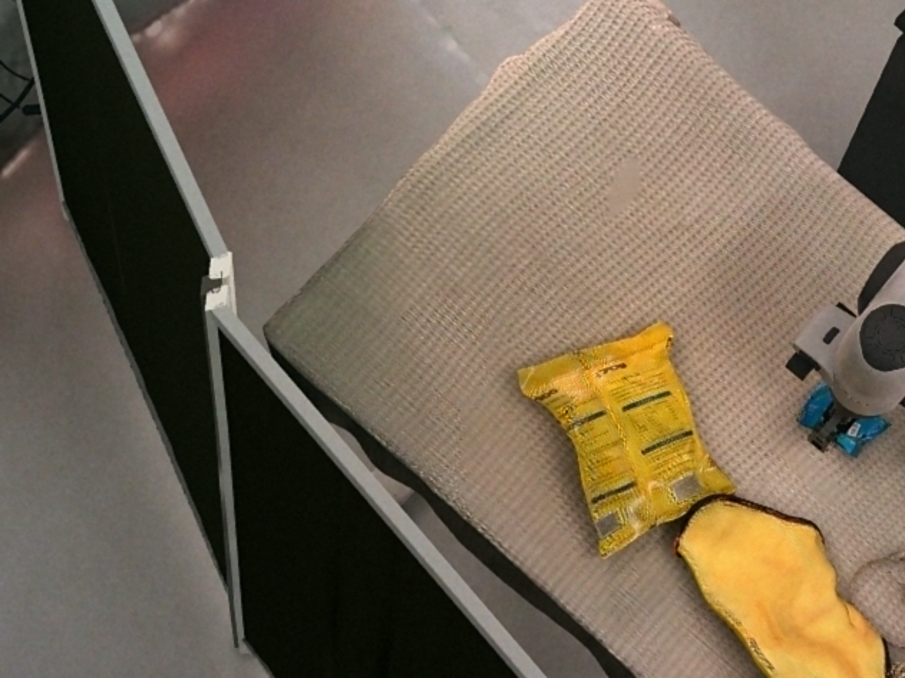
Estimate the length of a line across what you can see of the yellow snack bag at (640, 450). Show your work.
Physical size ≈ 21.4 cm
Edges: (591, 348), (673, 518)
Apparent size = √((673 − 591)² + (518 − 348)²) = 189 px
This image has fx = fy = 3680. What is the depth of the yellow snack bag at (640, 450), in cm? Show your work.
Distance from the camera = focal length × physical size / apparent size = 3680 × 21.4 / 189 = 416.7 cm
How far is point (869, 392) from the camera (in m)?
3.887
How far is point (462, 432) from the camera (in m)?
4.148
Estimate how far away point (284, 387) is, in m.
3.113
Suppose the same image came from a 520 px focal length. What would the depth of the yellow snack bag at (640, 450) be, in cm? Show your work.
Distance from the camera = focal length × physical size / apparent size = 520 × 21.4 / 189 = 58.9 cm
